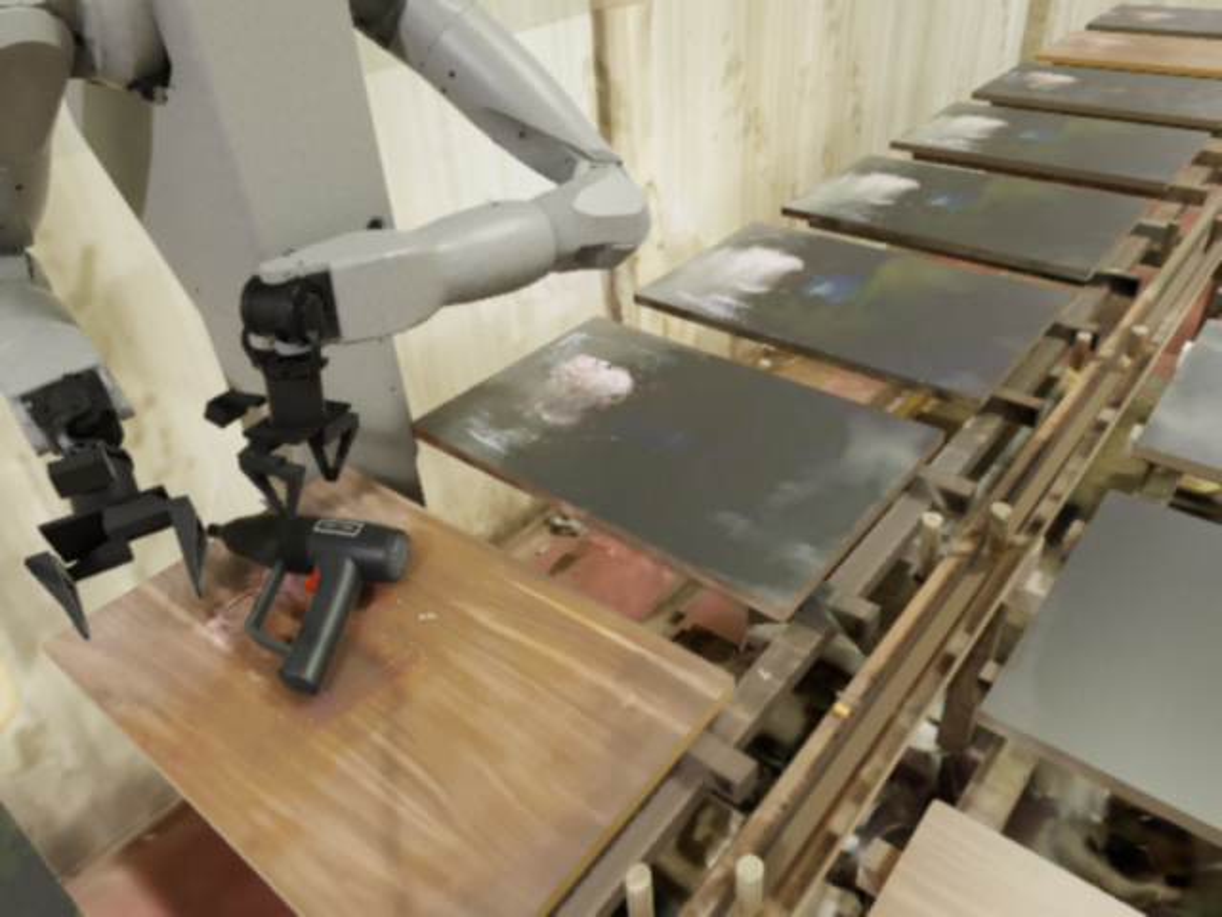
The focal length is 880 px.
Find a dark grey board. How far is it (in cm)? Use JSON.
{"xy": [795, 289], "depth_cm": 154.8}
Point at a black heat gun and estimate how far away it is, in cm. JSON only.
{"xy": [277, 547], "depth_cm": 98.0}
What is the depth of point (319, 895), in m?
0.707
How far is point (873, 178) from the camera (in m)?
1.980
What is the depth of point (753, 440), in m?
1.182
